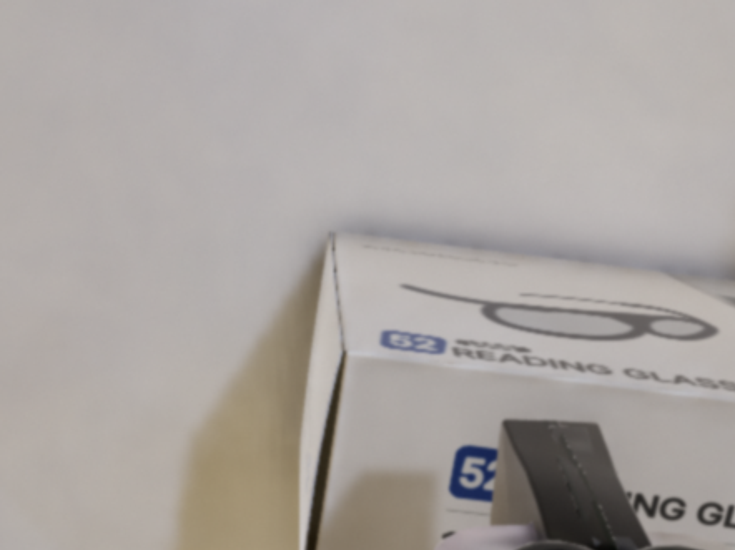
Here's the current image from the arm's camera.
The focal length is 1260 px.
(1) is the point at x=441, y=364 more distant from the lens than the point at x=215, y=464
A: Yes B: No
Solution: B
(2) How long would a straight line from the point at x=656, y=158 to the point at x=78, y=439 be?
A: 28.5 centimeters B: 55.6 centimeters C: 14.6 centimeters
Solution: C
(3) quick q: the point at x=656, y=158 under 38 centimeters from the cam?
A: No B: Yes
Solution: B
(4) For the log: distance between the point at x=426, y=454 and the point at x=486, y=115?
A: 4.4 centimeters B: 9.2 centimeters
Solution: B
(5) Estimate depth: the point at x=78, y=439.
A: 18.5 centimeters B: 29.5 centimeters C: 46.9 centimeters
Solution: B
(6) Compute the depth of the point at x=426, y=454 in camera coordinates.
A: 21.2 centimeters B: 32.3 centimeters
Solution: A
(7) Could you check if the point at x=499, y=255 is closer to the camera than 40 centimeters?
A: No B: Yes
Solution: B
(8) Can you estimate how far the point at x=215, y=464 is from the point at x=441, y=364?
A: 19.7 centimeters B: 10.7 centimeters C: 5.8 centimeters D: 36.3 centimeters
Solution: B
